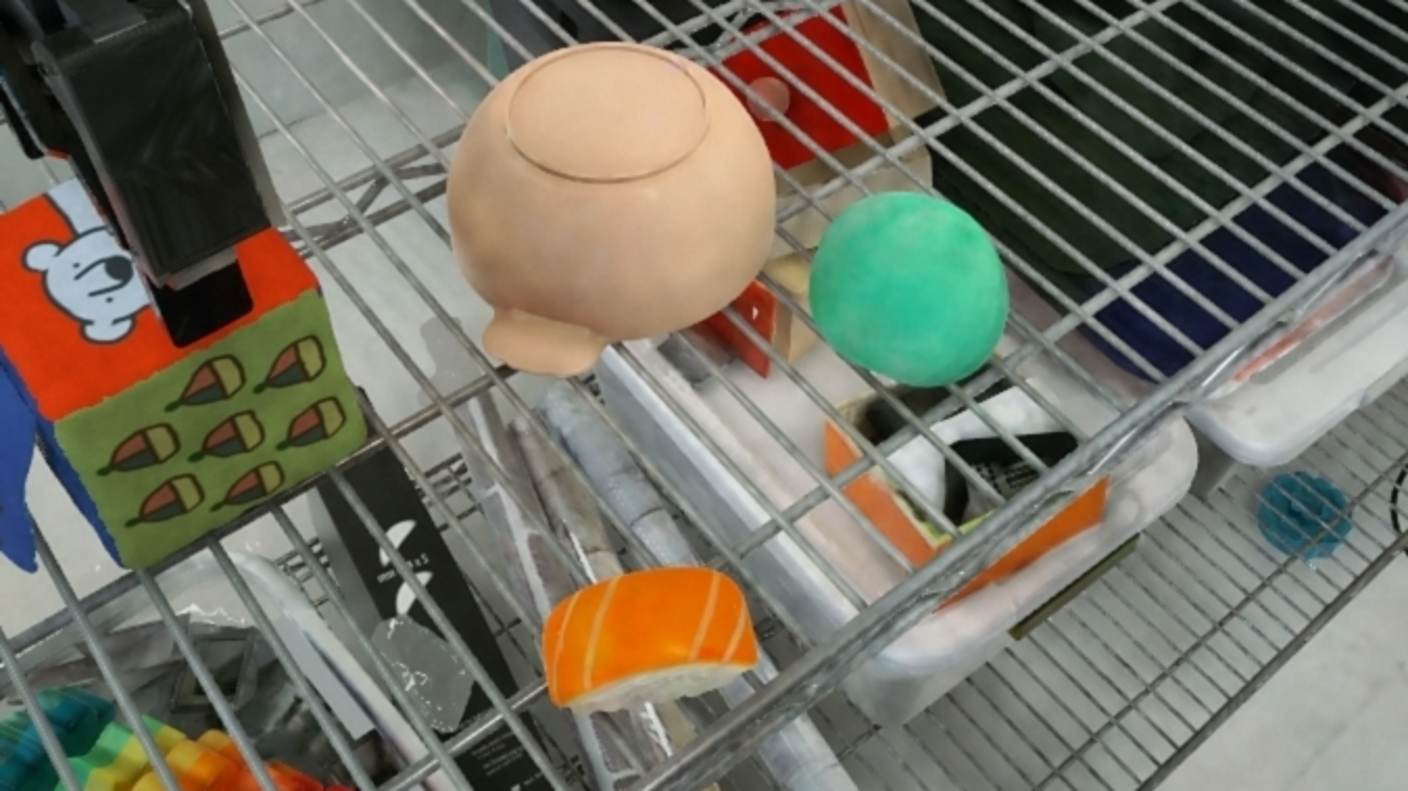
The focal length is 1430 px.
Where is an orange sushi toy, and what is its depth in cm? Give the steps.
Position in the image: (697, 629)
Edges: (544, 659), (748, 616)
Apparent span = sqrt((748 - 544)^2 + (659 - 616)^2) = 208 px
True span ≈ 5.7 cm
Distance from the camera = focal length * true span / apparent span = 1430 * 5.7 / 208 = 39.2 cm
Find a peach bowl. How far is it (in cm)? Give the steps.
Position in the image: (603, 249)
Edges: (453, 250), (766, 146)
Apparent span = sqrt((766 - 453)^2 + (250 - 146)^2) = 330 px
True span ≈ 11.5 cm
Distance from the camera = focal length * true span / apparent span = 1430 * 11.5 / 330 = 49.8 cm
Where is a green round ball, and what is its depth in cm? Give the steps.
Position in the image: (941, 284)
Edges: (817, 248), (1005, 326)
Apparent span = sqrt((1005 - 817)^2 + (326 - 248)^2) = 204 px
True span ≈ 6.6 cm
Distance from the camera = focal length * true span / apparent span = 1430 * 6.6 / 204 = 46.3 cm
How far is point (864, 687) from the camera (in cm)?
97.9
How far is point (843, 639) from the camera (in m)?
0.42
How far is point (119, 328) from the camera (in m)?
0.39
